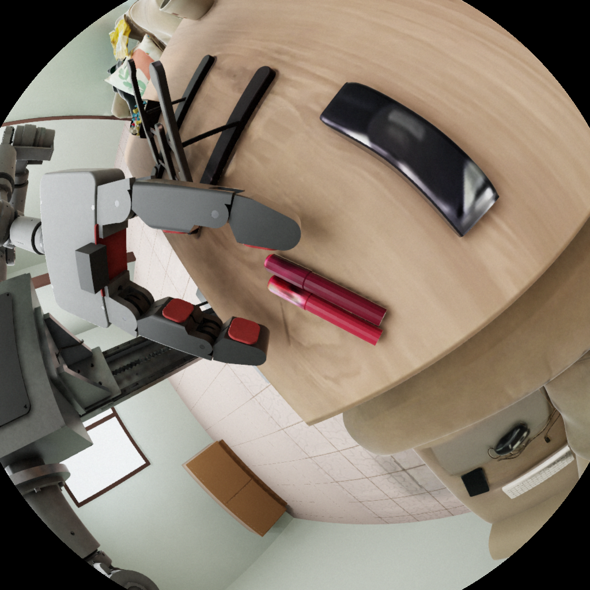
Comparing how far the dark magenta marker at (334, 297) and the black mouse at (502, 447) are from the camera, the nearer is the dark magenta marker.
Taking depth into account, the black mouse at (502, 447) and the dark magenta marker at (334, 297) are 70.4 cm apart.
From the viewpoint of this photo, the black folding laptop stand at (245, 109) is 20.8 cm away.
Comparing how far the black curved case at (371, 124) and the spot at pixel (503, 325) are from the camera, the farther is the spot at pixel (503, 325).
